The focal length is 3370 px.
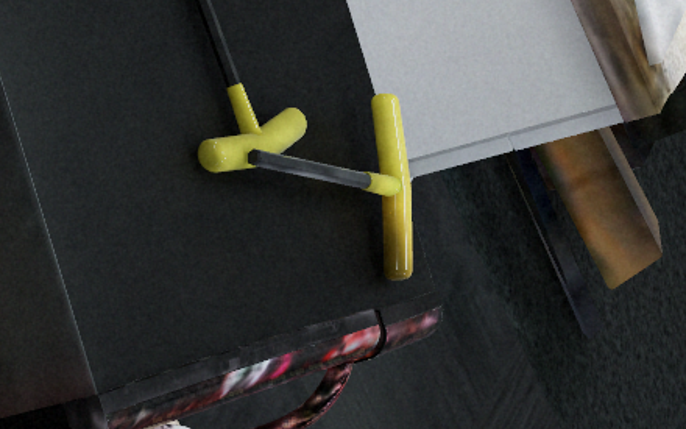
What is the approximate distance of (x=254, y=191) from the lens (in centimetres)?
218.2

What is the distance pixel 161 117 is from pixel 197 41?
8.6 cm

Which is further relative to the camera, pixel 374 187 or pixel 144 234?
pixel 374 187

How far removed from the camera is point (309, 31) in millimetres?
2308

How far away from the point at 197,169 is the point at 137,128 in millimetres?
66

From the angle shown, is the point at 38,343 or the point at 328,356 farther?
the point at 328,356

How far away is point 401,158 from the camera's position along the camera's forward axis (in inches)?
90.96

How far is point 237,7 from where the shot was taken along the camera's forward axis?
7.309 feet

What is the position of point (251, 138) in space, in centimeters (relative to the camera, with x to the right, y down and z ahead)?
(-5.8, -4.9, 215.8)

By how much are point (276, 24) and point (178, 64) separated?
14.8 cm

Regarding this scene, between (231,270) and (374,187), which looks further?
(374,187)

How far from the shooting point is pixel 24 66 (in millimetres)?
1977

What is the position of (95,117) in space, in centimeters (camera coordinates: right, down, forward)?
(-14.9, -5.8, 203.2)

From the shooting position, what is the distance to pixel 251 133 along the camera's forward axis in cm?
216.8

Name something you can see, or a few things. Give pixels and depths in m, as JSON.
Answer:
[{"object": "hex key", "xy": [295, 130], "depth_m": 2.207}]

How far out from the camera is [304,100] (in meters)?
2.275

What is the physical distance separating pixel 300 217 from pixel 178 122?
144mm

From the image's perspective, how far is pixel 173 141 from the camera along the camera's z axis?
210.7cm
